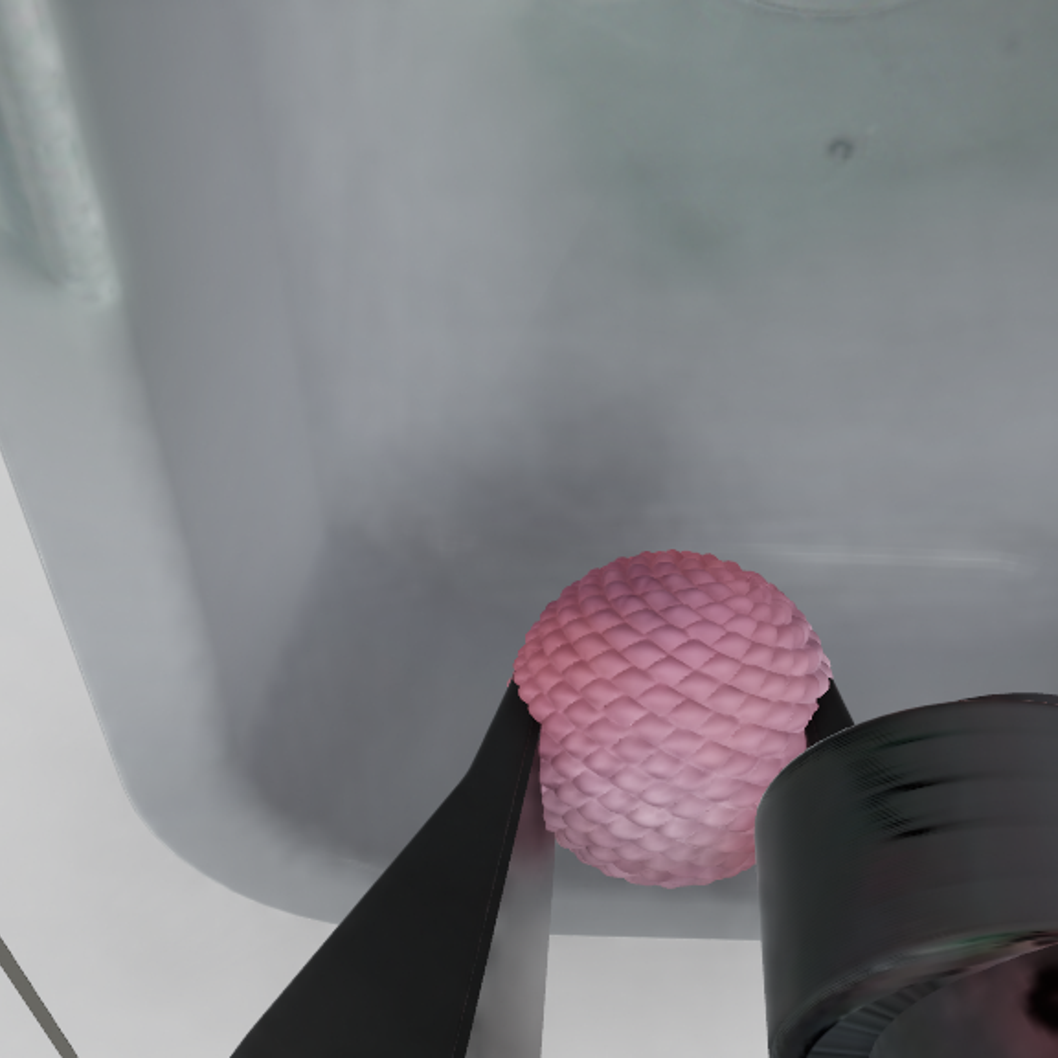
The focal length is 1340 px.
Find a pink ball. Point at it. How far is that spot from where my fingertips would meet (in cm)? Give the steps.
Where the fingertips would meet: pixel (680, 671), depth ~ 17.3 cm
Pink ball: pixel (645, 680), depth ~ 14.7 cm
Forward = object depth - fingertip depth = 14.7 - 17.3 = -2.6 cm
Right of the fingertips ~ -0.4 cm
Down from the fingertips ~ -0.2 cm
Total distance = sqrt(forward**2 + right**2 + down**2) = sqrt((-2.6)**2 + (-0.4)**2 + (-0.2)**2) = 2.6 cm
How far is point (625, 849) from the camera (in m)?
0.152
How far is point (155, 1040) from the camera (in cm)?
24.1
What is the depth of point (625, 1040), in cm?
24.1
